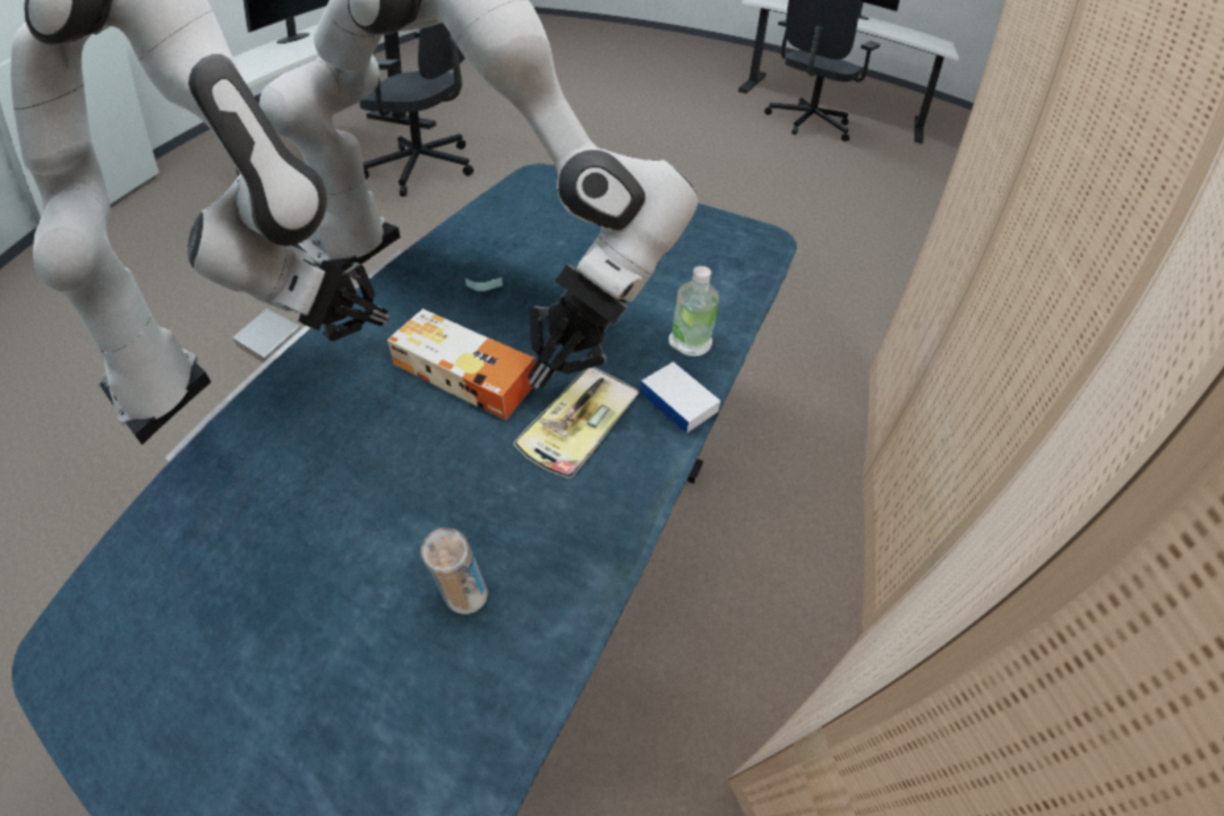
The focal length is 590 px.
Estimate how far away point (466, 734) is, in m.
0.491
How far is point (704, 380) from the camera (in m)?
0.914
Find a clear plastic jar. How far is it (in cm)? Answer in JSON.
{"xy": [468, 588], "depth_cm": 56.0}
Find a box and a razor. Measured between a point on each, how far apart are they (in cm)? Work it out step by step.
Box: at (466, 363), depth ≈ 81.8 cm
Razor: at (559, 434), depth ≈ 79.2 cm
Gap across the image ≈ 17.4 cm
Depth gap = 81.8 − 79.2 = 2.6 cm
Distance = √(gap across the image² + depth gap²) = √(17.4² + 2.6²) = 17.6 cm
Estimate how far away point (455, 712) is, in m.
0.508
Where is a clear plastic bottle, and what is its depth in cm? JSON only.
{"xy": [690, 338], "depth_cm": 91.9}
